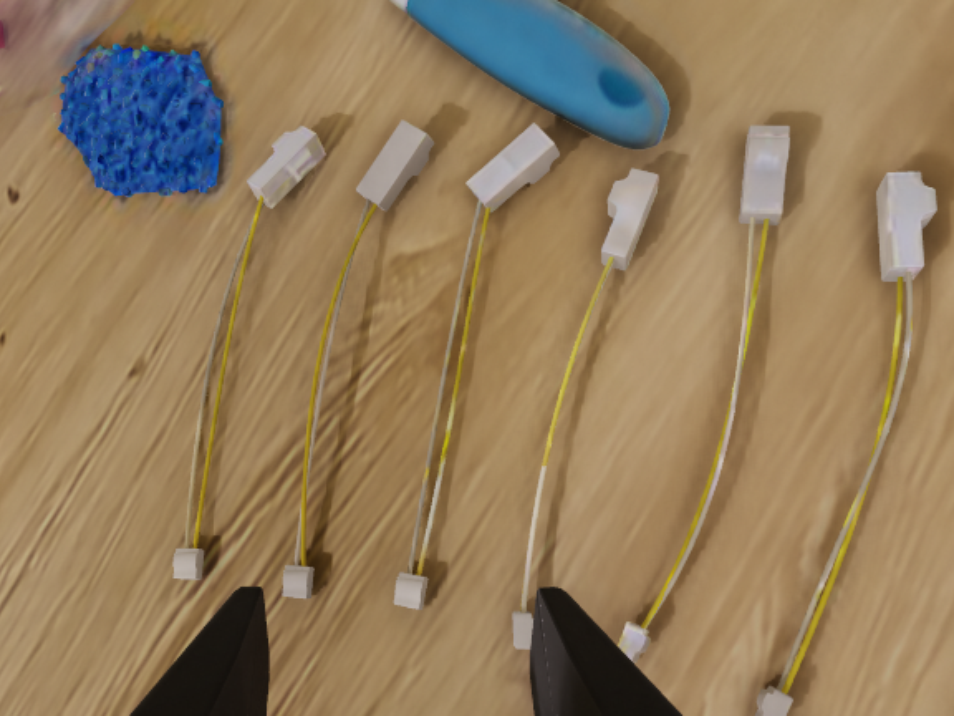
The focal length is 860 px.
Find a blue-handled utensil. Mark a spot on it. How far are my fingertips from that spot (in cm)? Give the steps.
Where the fingertips would meet: pixel (399, 624), depth: about 10.7 cm
Blue-handled utensil: pixel (610, 103), depth: about 24.5 cm
Forward = object depth - fingertip depth = 24.5 - 10.7 = 13.8 cm
Right of the fingertips: about 6.6 cm
Down from the fingertips: about -10.6 cm
Distance = sqrt(forward^2 + right^2 + down^2) = sqrt(13.8^2 + 6.6^2 + (-10.6)^2) = 18.6 cm
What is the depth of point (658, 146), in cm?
24.8
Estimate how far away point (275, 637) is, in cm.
23.9
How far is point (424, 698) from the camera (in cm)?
22.3
